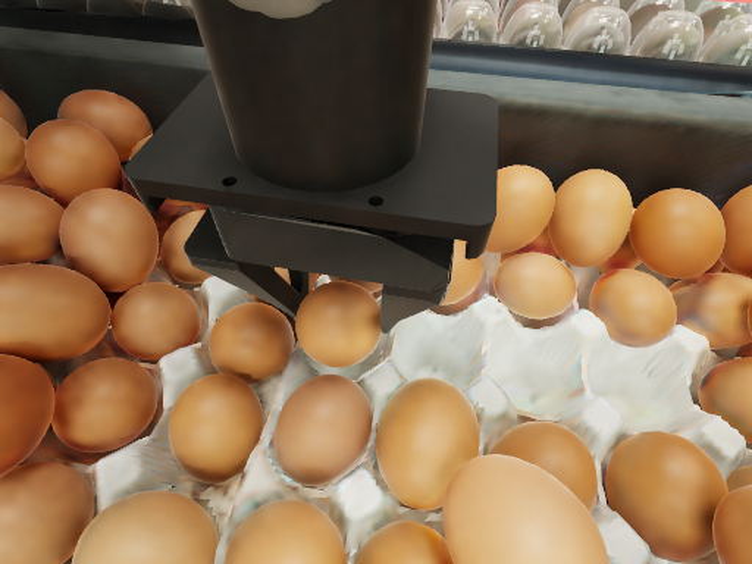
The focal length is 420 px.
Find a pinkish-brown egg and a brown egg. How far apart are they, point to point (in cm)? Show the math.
Pinkish-brown egg: at (341, 435), depth ≈ 17.1 cm
Brown egg: at (328, 317), depth ≈ 17.8 cm
Offset across the image ≈ 4.8 cm
Depth offset = 17.8 - 17.1 = 0.7 cm
Straight-line distance = √(offset across the image² + depth offset²) = √(4.8² + 0.7²) = 4.9 cm
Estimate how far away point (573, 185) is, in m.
0.22
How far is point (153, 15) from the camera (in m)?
0.30
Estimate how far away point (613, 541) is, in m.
0.15
